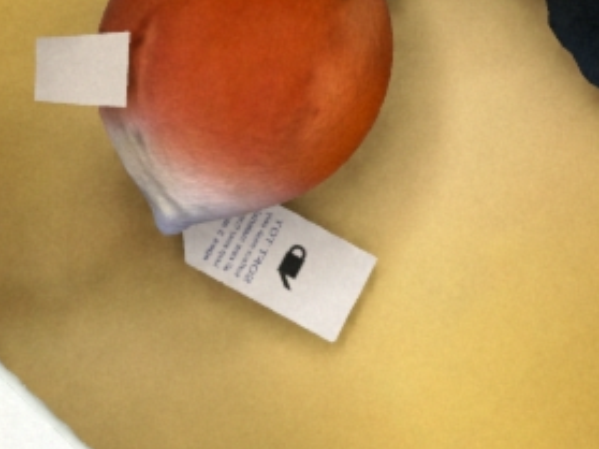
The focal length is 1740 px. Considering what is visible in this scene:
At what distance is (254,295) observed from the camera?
44.5 centimetres

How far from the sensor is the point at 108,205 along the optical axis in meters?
0.47

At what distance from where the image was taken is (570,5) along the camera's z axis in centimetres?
46.0

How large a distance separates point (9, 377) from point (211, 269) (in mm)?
161

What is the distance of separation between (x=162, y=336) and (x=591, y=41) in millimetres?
137

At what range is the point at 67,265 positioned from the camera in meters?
0.46

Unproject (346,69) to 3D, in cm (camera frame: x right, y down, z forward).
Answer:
(1.1, -3.6, 40.9)

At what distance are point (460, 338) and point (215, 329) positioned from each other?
0.06m

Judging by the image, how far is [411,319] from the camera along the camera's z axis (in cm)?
45.2

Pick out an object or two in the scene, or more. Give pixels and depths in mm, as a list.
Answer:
- red plush (252, 33): 398 mm

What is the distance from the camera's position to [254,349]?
0.45 metres

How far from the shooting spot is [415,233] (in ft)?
1.51

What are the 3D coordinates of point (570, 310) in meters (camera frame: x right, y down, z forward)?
(0.069, 0.022, 0.451)

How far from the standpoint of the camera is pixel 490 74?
1.561 ft
